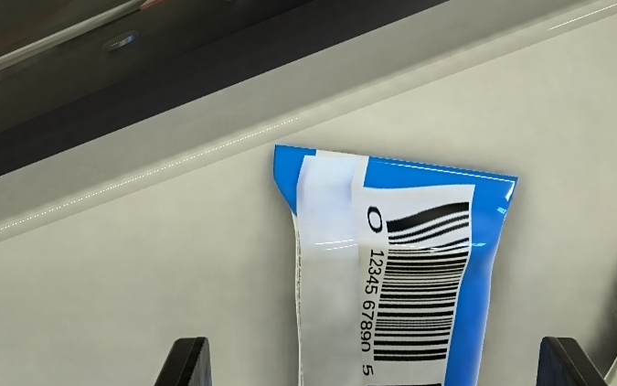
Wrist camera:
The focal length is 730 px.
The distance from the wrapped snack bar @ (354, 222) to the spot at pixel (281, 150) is 22 millimeters.
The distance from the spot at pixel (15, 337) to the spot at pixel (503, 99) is 127 millimeters.
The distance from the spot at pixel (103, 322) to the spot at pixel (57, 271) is 17 millimeters.
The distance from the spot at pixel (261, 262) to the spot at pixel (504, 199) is 55 millimeters.
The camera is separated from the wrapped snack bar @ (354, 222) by 141 millimeters.
